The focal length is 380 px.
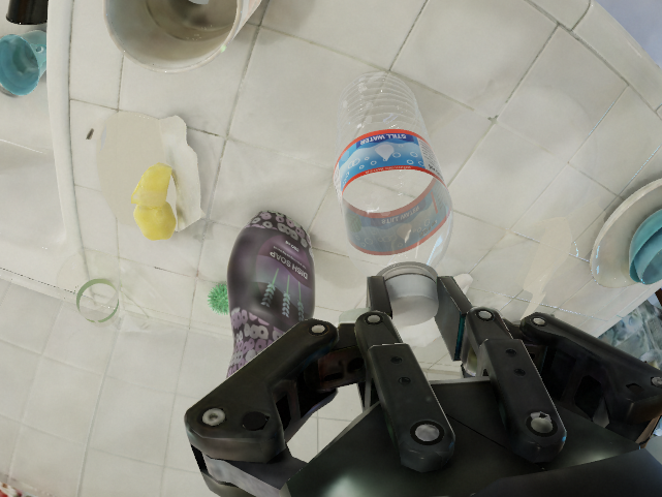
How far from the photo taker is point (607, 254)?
1.480 feet

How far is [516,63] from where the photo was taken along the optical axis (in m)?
0.277

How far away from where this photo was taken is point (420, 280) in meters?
0.160

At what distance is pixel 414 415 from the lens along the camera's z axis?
0.073 metres

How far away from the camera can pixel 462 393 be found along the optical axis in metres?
0.089

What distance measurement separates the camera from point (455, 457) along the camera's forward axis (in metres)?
0.068

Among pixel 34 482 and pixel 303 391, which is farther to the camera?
pixel 34 482

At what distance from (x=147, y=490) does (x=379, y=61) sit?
0.563 m

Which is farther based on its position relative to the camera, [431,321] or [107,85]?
[431,321]

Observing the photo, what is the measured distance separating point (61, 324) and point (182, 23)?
49.5cm

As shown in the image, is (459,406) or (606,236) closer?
(459,406)

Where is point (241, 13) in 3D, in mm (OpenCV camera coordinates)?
(-47, -121, 169)

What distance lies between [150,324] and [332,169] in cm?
40.1

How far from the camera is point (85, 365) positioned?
0.471 meters

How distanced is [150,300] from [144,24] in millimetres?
424

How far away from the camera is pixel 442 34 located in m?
0.264

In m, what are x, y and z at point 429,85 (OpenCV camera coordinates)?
(0.083, -0.139, 0.298)
